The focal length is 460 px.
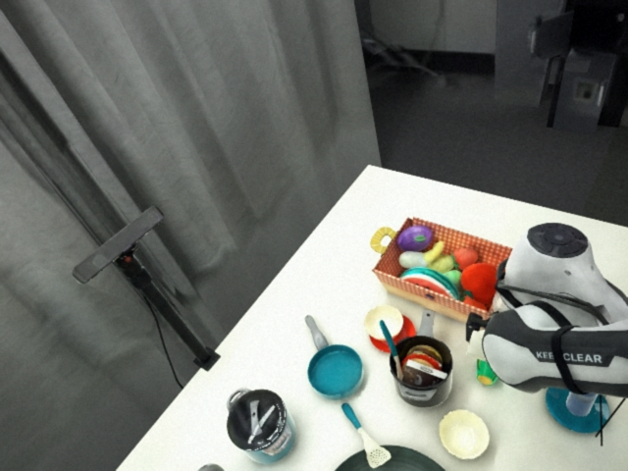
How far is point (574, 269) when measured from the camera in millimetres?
546

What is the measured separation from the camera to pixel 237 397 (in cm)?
86.9

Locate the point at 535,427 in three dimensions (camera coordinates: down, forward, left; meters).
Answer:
(0.337, 0.798, -0.388)

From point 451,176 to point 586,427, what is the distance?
1.794m

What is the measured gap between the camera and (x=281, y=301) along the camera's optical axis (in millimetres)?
1104

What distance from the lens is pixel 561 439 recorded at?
777 mm

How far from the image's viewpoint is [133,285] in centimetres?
83.6

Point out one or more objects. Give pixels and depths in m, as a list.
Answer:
- toy strawberry (462, 257): 0.988 m
- teal pot (282, 447): 0.782 m
- toy hamburger (431, 360): 0.840 m
- black pot lid (259, 431): 0.804 m
- cream bowl (468, 439): 0.804 m
- teal frying pan (338, 371): 0.944 m

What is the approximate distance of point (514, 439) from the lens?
0.792 meters

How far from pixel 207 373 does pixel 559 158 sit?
2.135 m

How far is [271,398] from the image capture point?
84.8cm

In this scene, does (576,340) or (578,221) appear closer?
(576,340)

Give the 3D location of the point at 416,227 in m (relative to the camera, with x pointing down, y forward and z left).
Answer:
(-0.019, 1.029, -0.232)

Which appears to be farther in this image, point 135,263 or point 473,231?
point 473,231

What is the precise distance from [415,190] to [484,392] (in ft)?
1.945

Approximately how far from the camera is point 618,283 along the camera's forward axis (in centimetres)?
95.3

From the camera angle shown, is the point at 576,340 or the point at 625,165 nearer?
the point at 576,340

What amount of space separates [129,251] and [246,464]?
45.6 centimetres
